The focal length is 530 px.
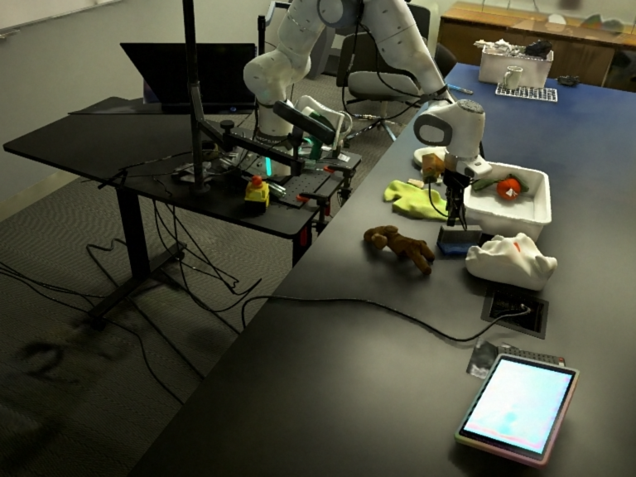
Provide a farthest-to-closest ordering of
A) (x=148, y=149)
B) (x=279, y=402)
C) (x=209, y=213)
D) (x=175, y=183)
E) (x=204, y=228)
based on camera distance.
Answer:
(x=204, y=228), (x=148, y=149), (x=175, y=183), (x=209, y=213), (x=279, y=402)

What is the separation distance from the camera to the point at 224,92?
186.2cm

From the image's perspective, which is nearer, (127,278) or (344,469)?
(344,469)

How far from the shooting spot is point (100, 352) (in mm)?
2189

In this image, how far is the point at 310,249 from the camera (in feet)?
5.30

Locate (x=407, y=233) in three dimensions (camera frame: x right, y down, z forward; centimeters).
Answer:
(28.6, -1.5, 171.1)

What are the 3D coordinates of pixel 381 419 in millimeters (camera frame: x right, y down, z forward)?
(135, 385, 1133)

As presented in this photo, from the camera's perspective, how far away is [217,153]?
1919mm

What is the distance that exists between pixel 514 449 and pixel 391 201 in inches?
39.93

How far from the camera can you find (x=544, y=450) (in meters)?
1.00

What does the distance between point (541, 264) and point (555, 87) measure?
196.7 cm

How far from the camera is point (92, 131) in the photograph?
2.09 metres

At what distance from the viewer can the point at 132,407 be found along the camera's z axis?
198.3 cm

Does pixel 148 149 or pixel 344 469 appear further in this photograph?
pixel 148 149

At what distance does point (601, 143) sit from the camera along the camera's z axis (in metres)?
2.37

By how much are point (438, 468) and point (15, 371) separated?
1766 millimetres

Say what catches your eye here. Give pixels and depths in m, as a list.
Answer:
- white plastic bag [520,266]: 1.466 m
- blue sponge [458,248]: 1.626 m
- brown plush animal [397,243]: 1.557 m
- tablet [528,389]: 1.137 m

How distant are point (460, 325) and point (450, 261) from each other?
27.4 centimetres
